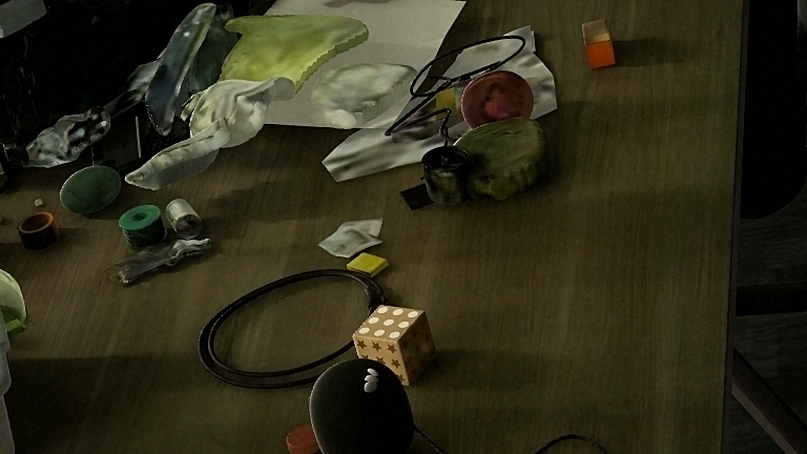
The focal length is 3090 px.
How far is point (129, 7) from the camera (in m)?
3.726
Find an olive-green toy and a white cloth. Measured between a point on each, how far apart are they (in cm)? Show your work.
Olive-green toy: pixel (501, 160), depth ≈ 341.0 cm
White cloth: pixel (240, 106), depth ≈ 353.5 cm
Offset in the image plane ≈ 30.2 cm
Depth offset = 353.5 - 341.0 = 12.5 cm
Total distance = √(offset in the image plane² + depth offset²) = √(30.2² + 12.5²) = 32.7 cm
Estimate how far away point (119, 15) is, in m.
3.718
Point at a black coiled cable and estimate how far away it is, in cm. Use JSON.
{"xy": [375, 305], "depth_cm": 326.3}
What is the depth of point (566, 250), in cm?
329.0
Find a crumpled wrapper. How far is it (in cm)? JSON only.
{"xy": [76, 130], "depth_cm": 364.6}
